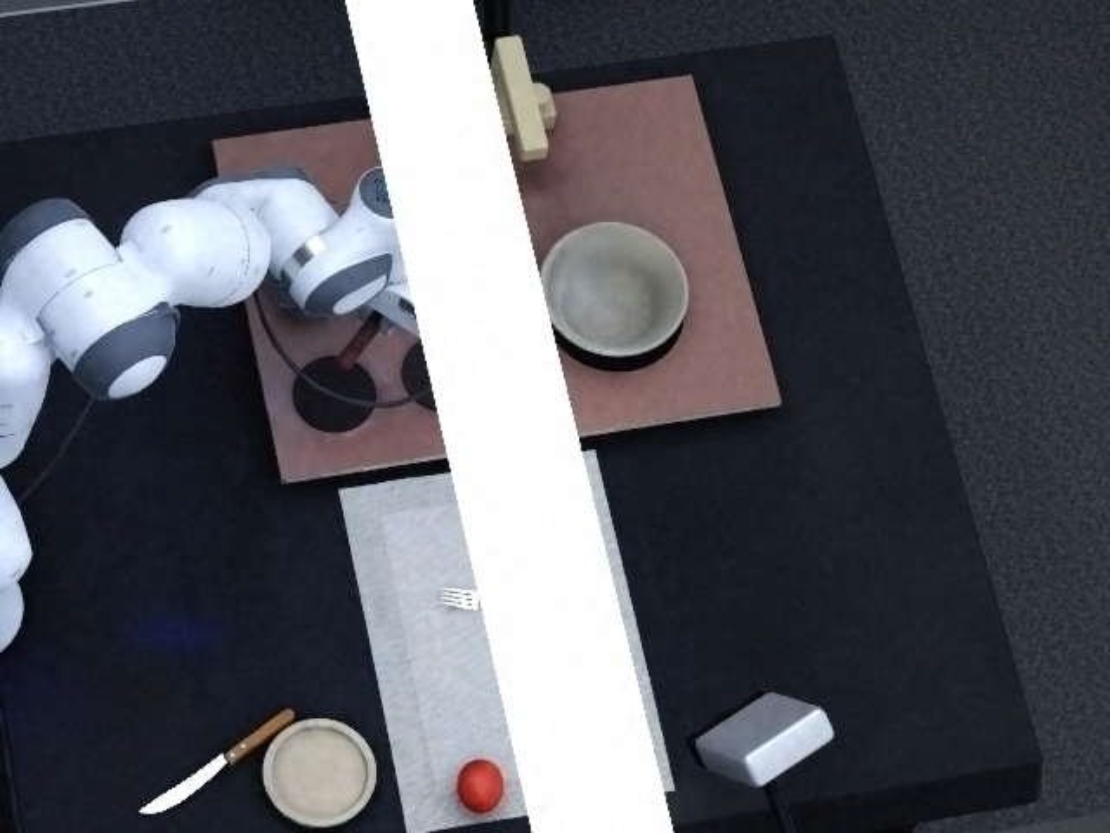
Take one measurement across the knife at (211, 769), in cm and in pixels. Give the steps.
Physical span ≈ 20.1 cm
Edges: (148, 813), (293, 713)
Span in pixels = √((293 - 148)² + (813 - 713)²) = 176 px
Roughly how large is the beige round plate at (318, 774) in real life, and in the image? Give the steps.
Physical span ≈ 12.8 cm
Edges: (279, 733), (357, 811)
Span in pixels = √((357 - 279)² + (811 - 733)²) = 110 px
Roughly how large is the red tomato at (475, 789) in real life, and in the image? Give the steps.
Physical span ≈ 5.6 cm
Edges: (462, 803), (497, 768)
Span in pixels = √((497 - 462)² + (803 - 768)²) = 49 px
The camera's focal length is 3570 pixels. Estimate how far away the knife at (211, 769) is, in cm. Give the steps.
Distance from the camera = focal length × physical span / span in pixels = 3570 × 20.1 / 176 = 407.7 cm
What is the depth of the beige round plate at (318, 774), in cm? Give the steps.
Distance from the camera = focal length × physical span / span in pixels = 3570 × 12.8 / 110 = 415.4 cm
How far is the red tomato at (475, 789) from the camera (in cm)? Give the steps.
Distance from the camera = focal length × physical span / span in pixels = 3570 × 5.6 / 49 = 408.0 cm
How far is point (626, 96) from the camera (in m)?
4.445
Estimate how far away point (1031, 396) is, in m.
5.310
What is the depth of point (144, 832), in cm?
400.5
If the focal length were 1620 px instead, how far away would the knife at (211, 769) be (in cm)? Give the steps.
Distance from the camera = focal length × physical span / span in pixels = 1620 × 20.1 / 176 = 185.0 cm
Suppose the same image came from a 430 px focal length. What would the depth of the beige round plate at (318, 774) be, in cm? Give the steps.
Distance from the camera = focal length × physical span / span in pixels = 430 × 12.8 / 110 = 50.0 cm
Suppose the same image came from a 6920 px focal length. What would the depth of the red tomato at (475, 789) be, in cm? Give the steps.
Distance from the camera = focal length × physical span / span in pixels = 6920 × 5.6 / 49 = 790.9 cm
